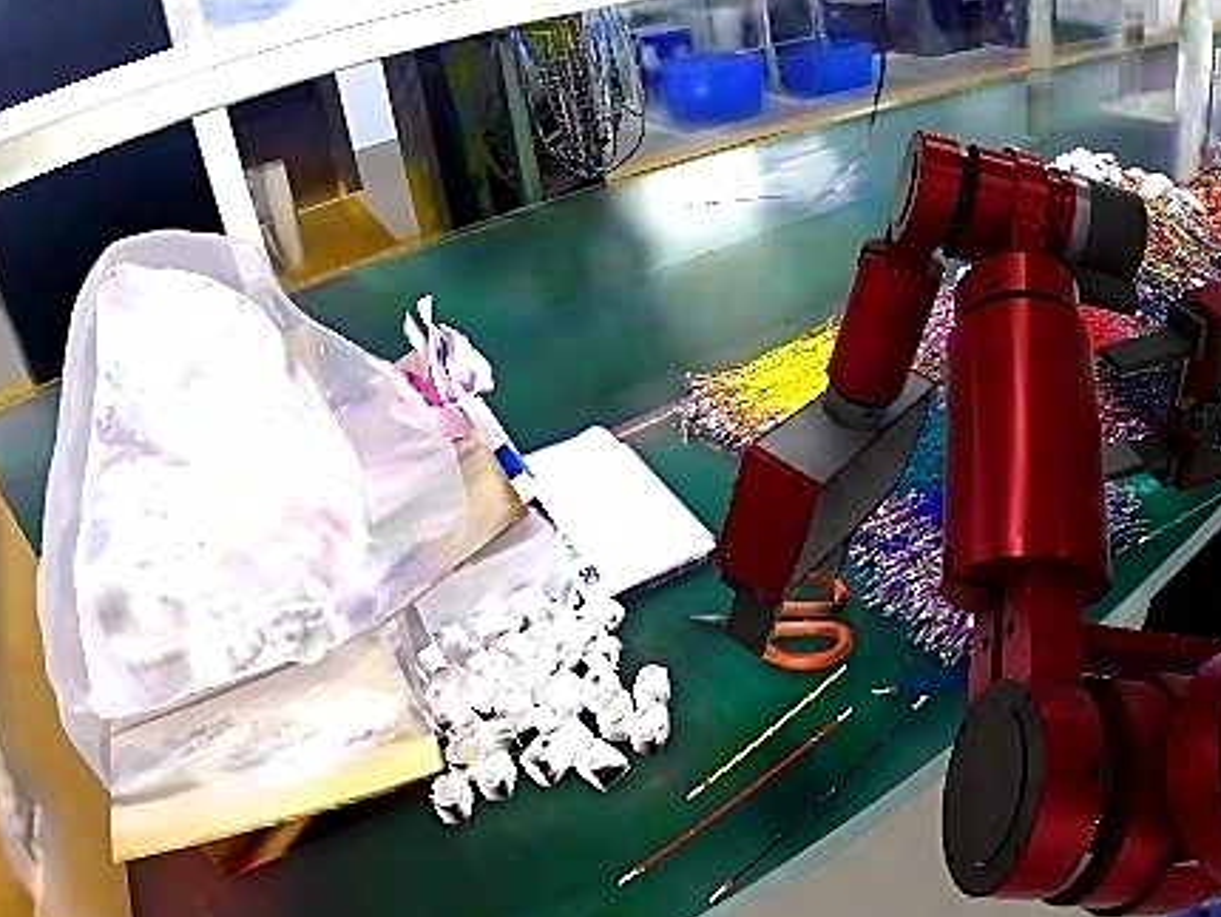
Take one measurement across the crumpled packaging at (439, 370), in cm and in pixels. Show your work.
Real size ≈ 5.0 cm
Edge pixels: (415, 391), (468, 345)
Size in pixels = √((468 - 415)² + (391 - 345)²) = 70 px
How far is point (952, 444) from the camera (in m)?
0.318
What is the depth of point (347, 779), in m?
0.379
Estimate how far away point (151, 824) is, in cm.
34.0
